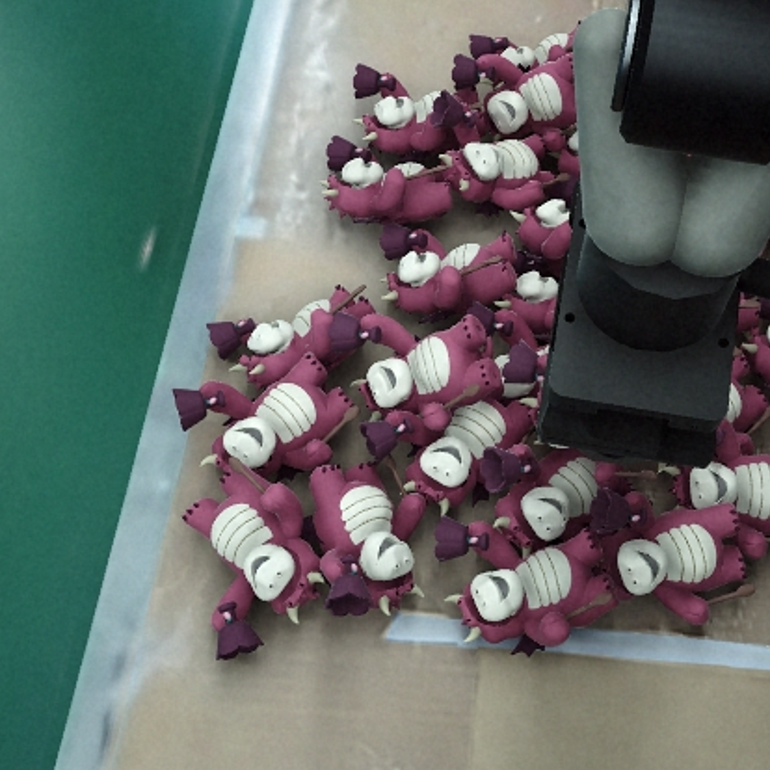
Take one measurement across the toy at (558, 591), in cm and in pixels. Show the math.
Actual size ≈ 7.4 cm
Endpoints: (466, 584), (618, 597)
Size in the image = √((618 − 466)² + (597 − 584)²) = 153 px
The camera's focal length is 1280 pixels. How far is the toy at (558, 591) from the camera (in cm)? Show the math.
Depth = focal length × actual size / size in the image = 1280 × 7.4 / 153 = 61.9 cm
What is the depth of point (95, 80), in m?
0.847
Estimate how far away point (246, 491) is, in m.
0.630
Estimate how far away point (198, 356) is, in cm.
72.0
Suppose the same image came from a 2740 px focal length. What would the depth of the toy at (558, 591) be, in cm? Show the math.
Depth = focal length × actual size / size in the image = 2740 × 7.4 / 153 = 132.5 cm
